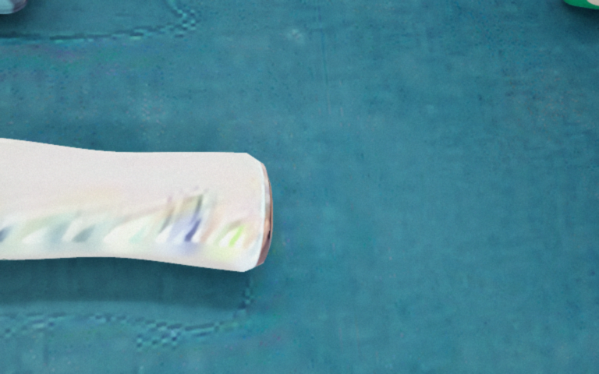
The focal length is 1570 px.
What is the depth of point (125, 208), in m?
0.841
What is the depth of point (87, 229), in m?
0.839
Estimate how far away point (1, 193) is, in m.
0.823
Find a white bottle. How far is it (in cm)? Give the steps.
Location: (219, 227)
Endpoints: (132, 258), (137, 152)
Apparent size = sqrt((137 - 132)^2 + (258 - 152)^2) = 106 px
Physical size: about 5.8 cm
Distance = focal length * physical size / apparent size = 1570 * 5.8 / 106 = 85.9 cm
